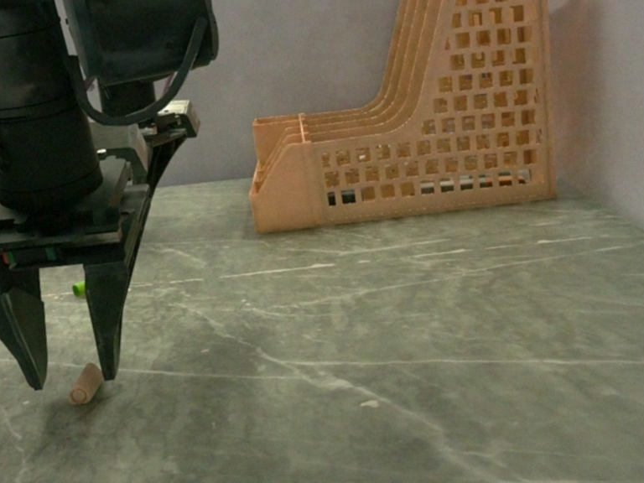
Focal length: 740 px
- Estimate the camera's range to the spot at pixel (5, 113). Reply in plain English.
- In this image, the depth of the spot at pixel (5, 113) is roughly 378 mm.
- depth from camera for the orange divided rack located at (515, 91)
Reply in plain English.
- The orange divided rack located at (515, 91) appears at a camera distance of 879 mm.
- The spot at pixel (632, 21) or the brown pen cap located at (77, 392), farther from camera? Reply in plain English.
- Seen from the camera, of the spot at pixel (632, 21) and the brown pen cap located at (77, 392) the further one is the spot at pixel (632, 21).
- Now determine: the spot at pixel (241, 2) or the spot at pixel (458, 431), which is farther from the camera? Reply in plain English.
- Of the two, the spot at pixel (241, 2) and the spot at pixel (458, 431), the farther is the spot at pixel (241, 2).
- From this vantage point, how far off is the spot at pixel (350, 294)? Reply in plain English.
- Looking through the camera, the spot at pixel (350, 294) is about 561 mm away.
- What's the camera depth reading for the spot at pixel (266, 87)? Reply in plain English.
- In this image, the depth of the spot at pixel (266, 87) is roughly 1134 mm.
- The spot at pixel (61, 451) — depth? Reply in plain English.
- The image puts the spot at pixel (61, 451) at a depth of 382 mm.
